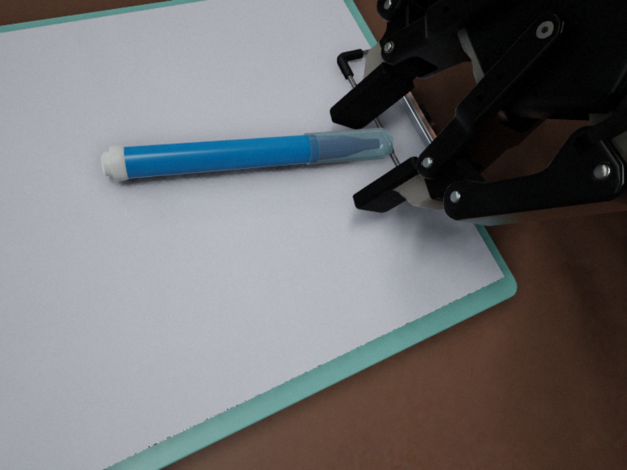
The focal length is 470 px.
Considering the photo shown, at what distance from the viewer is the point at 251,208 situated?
225 millimetres

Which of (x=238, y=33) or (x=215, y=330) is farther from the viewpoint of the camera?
(x=238, y=33)

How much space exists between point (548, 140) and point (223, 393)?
0.24 metres

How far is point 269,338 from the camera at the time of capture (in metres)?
0.20

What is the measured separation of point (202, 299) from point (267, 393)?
4.9 cm

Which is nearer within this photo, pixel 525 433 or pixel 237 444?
pixel 237 444

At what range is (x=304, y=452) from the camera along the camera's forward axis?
7.72 inches

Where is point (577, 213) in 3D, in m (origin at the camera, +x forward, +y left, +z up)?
(0.155, -0.088, 0.007)

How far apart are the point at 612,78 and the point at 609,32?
0.01 m

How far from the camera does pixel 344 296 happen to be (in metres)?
0.22

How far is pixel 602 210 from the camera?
148mm

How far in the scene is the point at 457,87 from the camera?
29.3 cm

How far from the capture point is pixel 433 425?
0.21 meters

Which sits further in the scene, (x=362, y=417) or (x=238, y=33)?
(x=238, y=33)

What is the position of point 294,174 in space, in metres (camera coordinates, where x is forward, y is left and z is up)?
(0.237, 0.010, 0.031)

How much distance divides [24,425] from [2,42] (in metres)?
0.18

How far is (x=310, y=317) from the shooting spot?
211 millimetres
